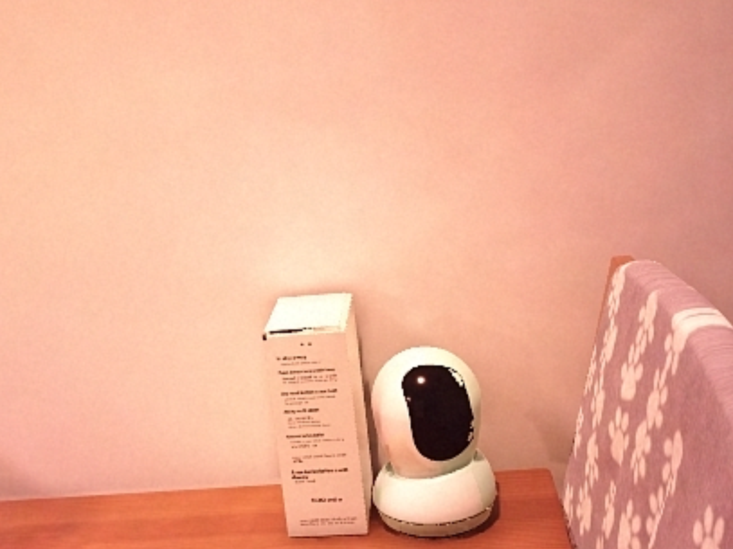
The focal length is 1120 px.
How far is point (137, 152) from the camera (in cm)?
80.8
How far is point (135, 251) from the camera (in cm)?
82.4
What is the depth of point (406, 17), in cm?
76.5
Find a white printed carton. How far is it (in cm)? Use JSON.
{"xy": [325, 324], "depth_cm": 72.8}
